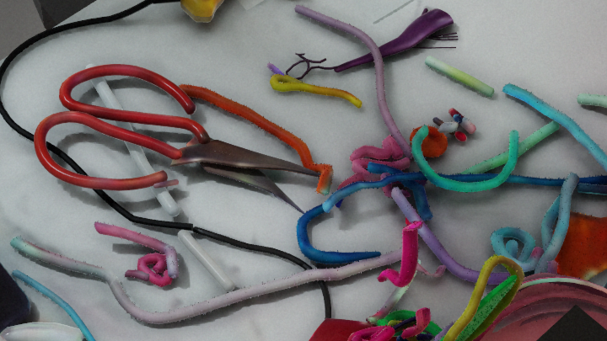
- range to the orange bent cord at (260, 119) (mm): 1019
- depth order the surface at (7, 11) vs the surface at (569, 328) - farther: surface at (7, 11)
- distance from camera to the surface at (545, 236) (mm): 980
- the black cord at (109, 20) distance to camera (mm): 1064
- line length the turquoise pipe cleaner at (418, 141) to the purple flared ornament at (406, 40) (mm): 85
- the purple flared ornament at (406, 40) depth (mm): 1055
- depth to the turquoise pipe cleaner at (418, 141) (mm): 996
